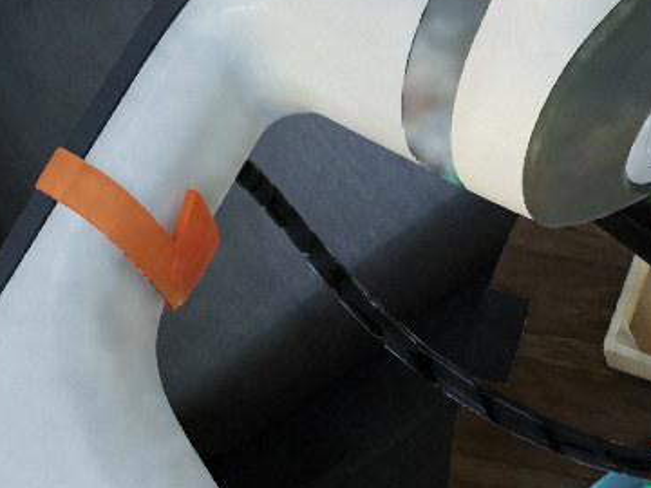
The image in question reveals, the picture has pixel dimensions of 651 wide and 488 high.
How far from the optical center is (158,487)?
0.453m

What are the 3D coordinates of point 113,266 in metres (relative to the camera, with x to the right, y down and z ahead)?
(-0.065, 0.007, 0.513)

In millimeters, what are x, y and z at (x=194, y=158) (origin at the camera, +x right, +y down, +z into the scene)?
(-42, -28, 538)

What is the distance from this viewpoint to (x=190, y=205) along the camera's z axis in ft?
1.758

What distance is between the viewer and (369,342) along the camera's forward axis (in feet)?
6.115

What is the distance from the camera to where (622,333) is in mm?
825

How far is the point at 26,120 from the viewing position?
1662 mm

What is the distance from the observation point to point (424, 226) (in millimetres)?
1604

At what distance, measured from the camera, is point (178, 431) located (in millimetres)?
494

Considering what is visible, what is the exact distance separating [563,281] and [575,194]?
15.75 inches

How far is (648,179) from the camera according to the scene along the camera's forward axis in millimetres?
517

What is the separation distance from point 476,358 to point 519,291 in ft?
0.142

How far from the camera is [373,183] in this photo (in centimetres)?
157.2

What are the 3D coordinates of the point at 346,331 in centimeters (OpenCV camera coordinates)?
(2.2, 9.3, 176.7)
